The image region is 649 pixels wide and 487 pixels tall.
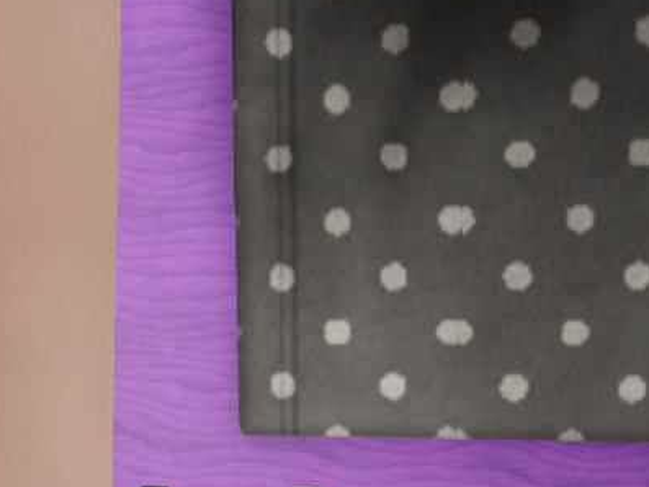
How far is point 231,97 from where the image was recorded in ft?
0.842

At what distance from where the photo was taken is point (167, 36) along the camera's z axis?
0.255m

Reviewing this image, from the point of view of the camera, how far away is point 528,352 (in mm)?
260

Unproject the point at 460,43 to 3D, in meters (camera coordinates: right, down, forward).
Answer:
(0.040, -0.061, 0.253)

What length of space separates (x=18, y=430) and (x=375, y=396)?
0.658 feet

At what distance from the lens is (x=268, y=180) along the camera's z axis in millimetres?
254

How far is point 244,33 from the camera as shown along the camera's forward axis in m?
0.251

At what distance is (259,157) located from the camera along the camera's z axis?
0.831 feet

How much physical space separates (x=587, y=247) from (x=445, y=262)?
4.3 centimetres

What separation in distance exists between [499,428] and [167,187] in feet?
0.441

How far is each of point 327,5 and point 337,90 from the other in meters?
0.026

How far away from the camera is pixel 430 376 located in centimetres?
26.0

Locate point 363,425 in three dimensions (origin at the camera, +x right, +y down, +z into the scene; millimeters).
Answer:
(13, 60, 260)

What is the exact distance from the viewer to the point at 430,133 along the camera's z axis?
10.03 inches

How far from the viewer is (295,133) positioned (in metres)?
0.253

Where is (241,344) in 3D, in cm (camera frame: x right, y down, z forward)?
(-2.8, 3.3, 25.7)

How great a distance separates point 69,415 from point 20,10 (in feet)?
0.631
